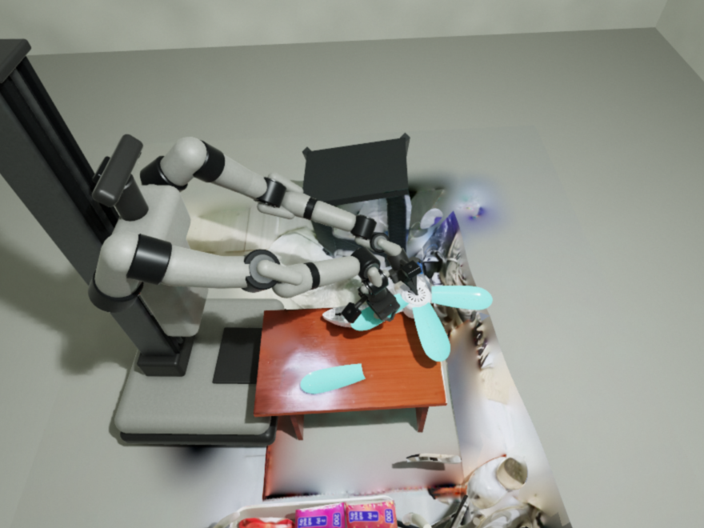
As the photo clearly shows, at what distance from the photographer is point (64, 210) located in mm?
989

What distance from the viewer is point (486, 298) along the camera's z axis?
4.732 feet

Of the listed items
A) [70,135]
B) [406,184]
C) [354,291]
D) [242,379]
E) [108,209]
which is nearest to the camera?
[70,135]

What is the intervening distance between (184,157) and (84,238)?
27.7cm

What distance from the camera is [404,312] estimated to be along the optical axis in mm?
1494

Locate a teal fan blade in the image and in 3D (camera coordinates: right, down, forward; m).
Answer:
(439, 346), at (0.244, 0.227, 1.346)

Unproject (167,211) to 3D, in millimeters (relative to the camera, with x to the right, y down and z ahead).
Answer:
(-406, -116, 1069)

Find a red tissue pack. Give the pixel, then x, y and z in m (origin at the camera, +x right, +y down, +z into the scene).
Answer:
[370,526], at (0.041, 0.569, 1.058)

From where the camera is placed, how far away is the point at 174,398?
150.1 cm

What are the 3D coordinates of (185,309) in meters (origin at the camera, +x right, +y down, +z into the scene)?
(-0.424, 0.114, 1.239)

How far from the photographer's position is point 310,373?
1.39 meters

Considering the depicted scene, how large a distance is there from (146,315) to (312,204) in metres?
0.54

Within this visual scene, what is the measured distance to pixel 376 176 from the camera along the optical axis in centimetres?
175.4

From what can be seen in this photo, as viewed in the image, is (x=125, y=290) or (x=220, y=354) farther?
(x=220, y=354)

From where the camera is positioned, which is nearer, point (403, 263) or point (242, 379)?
point (403, 263)

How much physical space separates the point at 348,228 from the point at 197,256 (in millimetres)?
510

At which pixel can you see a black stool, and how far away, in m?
(384,171), 1.767 m

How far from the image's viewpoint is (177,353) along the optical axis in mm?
1494

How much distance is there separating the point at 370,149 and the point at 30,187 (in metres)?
1.17

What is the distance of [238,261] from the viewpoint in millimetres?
1009
